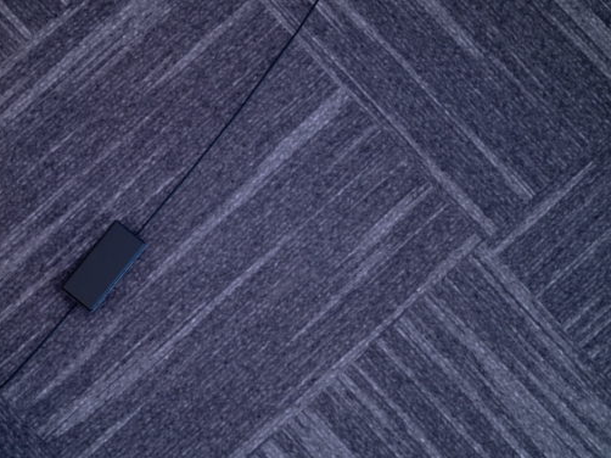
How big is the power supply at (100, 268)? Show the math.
Real size: about 11.5 cm
Endpoints: (75, 300), (131, 231)
Apparent size = sqrt((131 - 75)^2 + (300 - 231)^2) = 89 px
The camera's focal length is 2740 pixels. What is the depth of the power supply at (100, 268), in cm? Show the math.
Distance = focal length * real size / apparent size = 2740 * 11.5 / 89 = 354.0 cm
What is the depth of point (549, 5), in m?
3.648
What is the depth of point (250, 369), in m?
3.563
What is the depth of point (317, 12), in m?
3.630
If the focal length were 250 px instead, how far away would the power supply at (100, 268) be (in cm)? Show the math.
Distance = focal length * real size / apparent size = 250 * 11.5 / 89 = 32.3 cm
